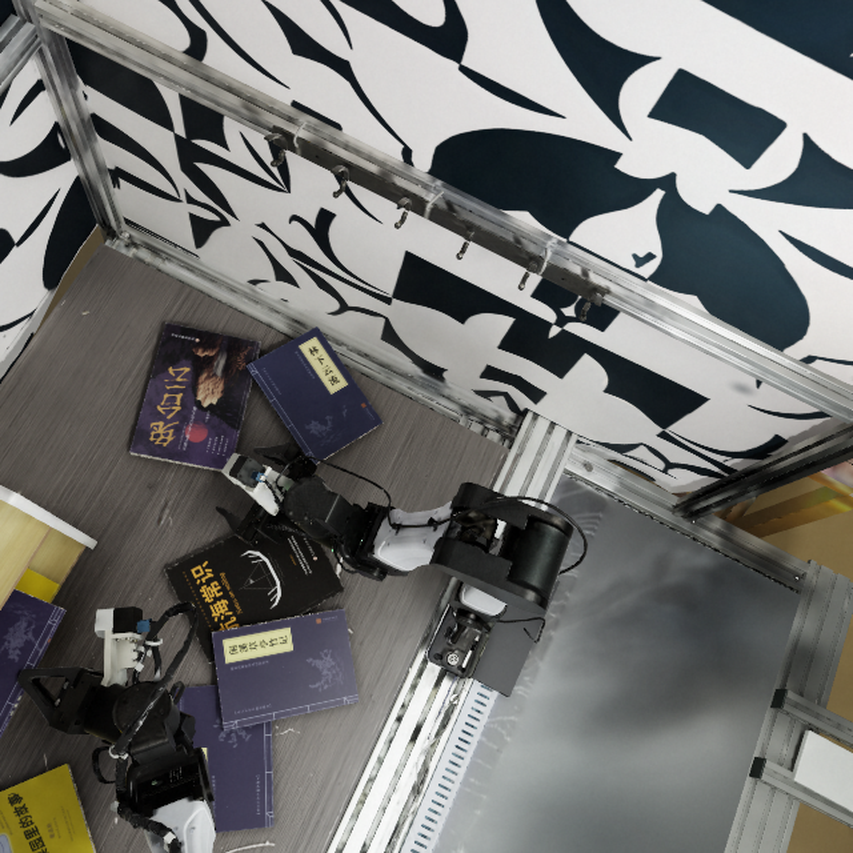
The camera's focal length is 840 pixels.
Let's figure out how wide the dark blue book at (315, 652) is. -> 0.130 metres or so.
Let's figure out how wide the dark book at (193, 435) is. -> 0.145 metres or so.
Report the longest visible dimension of the dark blue book at (315, 652). -> It comes to about 0.183 metres.
